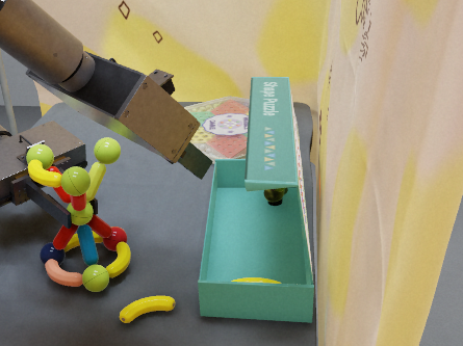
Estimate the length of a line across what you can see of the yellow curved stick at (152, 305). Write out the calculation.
Actual span ≈ 6.6 cm
Edge pixels: (119, 315), (173, 299)
Span in pixels = √((173 − 119)² + (315 − 299)²) = 56 px
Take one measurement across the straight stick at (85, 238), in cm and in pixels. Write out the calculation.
Actual span ≈ 5.1 cm
Edge pixels: (82, 225), (92, 264)
Span in pixels = √((92 − 82)² + (264 − 225)²) = 40 px
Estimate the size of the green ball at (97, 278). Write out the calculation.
Actual span ≈ 3.3 cm
Edge pixels: (82, 278), (109, 278)
Span in pixels = 109 − 82 = 27 px
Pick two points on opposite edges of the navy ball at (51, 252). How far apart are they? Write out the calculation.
Actual span ≈ 3.4 cm
Edge pixels: (39, 252), (65, 254)
Span in pixels = √((65 − 39)² + (254 − 252)²) = 26 px
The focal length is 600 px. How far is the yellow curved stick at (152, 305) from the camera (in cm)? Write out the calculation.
Depth = focal length × actual span / span in pixels = 600 × 6.6 / 56 = 70.7 cm
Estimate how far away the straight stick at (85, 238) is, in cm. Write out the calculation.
Depth = focal length × actual span / span in pixels = 600 × 5.1 / 40 = 76.5 cm
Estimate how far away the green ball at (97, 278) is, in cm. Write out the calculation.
Depth = focal length × actual span / span in pixels = 600 × 3.3 / 27 = 73.3 cm
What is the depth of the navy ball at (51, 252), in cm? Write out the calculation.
Depth = focal length × actual span / span in pixels = 600 × 3.4 / 26 = 78.5 cm
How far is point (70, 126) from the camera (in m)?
1.256
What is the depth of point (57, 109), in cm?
134.7
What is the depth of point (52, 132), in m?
0.884
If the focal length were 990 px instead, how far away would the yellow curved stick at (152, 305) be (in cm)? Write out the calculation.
Depth = focal length × actual span / span in pixels = 990 × 6.6 / 56 = 116.7 cm
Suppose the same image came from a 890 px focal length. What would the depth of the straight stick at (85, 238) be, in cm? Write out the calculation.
Depth = focal length × actual span / span in pixels = 890 × 5.1 / 40 = 113.5 cm
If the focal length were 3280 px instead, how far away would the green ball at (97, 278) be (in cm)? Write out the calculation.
Depth = focal length × actual span / span in pixels = 3280 × 3.3 / 27 = 400.9 cm
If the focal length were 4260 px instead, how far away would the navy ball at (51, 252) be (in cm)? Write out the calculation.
Depth = focal length × actual span / span in pixels = 4260 × 3.4 / 26 = 557.1 cm
